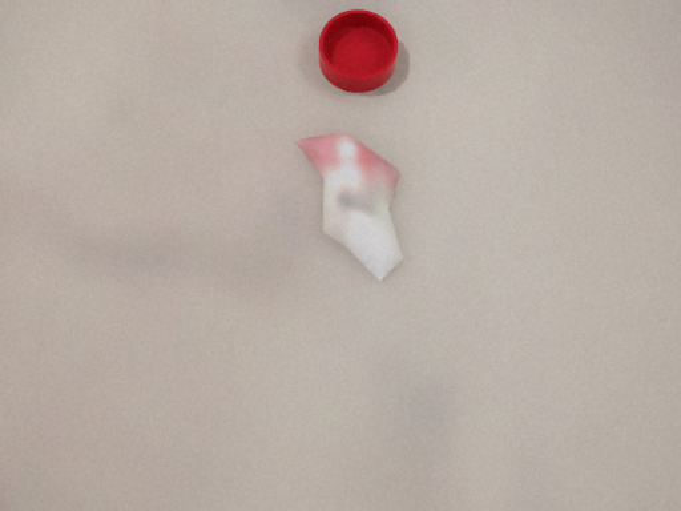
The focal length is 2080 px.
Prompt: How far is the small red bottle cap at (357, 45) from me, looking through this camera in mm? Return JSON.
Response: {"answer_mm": 744}

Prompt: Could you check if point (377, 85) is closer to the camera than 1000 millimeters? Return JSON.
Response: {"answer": true}

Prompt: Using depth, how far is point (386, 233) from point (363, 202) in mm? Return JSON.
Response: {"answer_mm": 14}

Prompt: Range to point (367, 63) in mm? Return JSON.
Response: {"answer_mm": 741}

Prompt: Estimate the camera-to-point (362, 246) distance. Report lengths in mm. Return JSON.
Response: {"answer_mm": 710}

